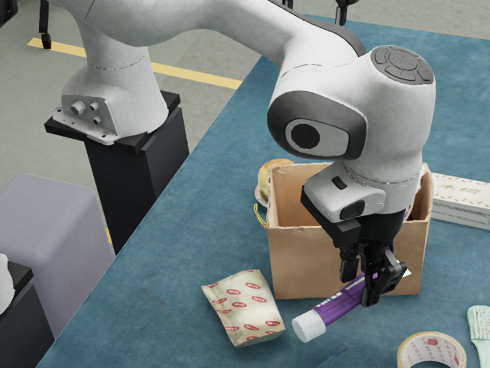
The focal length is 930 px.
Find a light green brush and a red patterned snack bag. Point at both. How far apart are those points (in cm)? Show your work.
Light green brush: at (485, 325), depth ≈ 133.2 cm
Red patterned snack bag: at (248, 292), depth ≈ 139.8 cm
Offset in the image plane ≈ 34.4 cm
Depth offset = 139.8 - 133.2 = 6.6 cm
Straight-line distance = sqrt(offset in the image plane^2 + depth offset^2) = sqrt(34.4^2 + 6.6^2) = 35.0 cm
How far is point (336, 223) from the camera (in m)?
1.056
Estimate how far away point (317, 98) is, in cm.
98.5
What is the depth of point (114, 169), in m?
1.794
